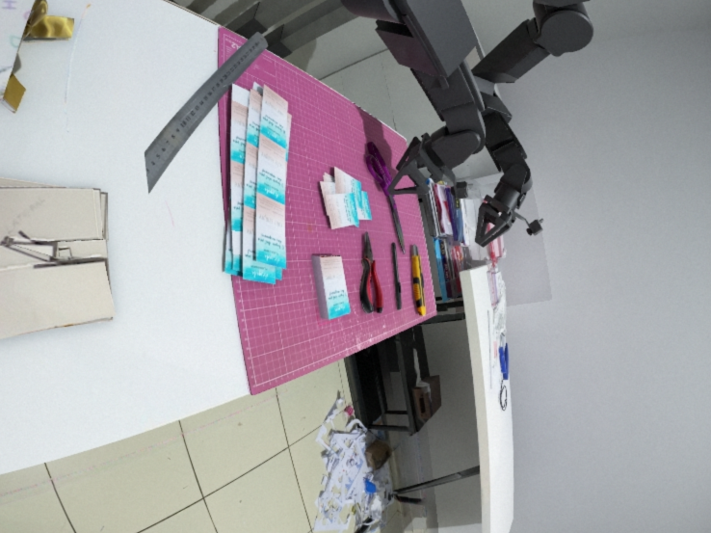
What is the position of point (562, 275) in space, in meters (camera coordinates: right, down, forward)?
(1.017, 0.041, 1.594)

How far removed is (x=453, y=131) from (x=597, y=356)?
1.558m

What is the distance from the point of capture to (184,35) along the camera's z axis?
330 mm

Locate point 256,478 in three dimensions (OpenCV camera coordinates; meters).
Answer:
(-0.379, 0.814, 1.200)

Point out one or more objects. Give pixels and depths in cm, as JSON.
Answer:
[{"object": "yellow utility knife", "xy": [417, 289], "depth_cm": 74.2}]

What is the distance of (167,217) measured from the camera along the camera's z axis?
11.85 inches

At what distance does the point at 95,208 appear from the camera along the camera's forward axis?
0.231 meters

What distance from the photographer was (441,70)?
0.410m

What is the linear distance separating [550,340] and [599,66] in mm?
1459

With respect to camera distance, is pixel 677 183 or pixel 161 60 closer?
pixel 161 60

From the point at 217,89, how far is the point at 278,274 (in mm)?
230

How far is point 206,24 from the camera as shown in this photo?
0.360m

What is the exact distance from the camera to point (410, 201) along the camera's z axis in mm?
837

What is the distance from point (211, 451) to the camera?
1.067m

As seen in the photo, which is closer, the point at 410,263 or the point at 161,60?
the point at 161,60

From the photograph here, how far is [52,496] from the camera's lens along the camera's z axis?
0.575 meters

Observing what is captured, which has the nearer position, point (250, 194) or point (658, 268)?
point (250, 194)

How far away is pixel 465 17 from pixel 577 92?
1.591 meters
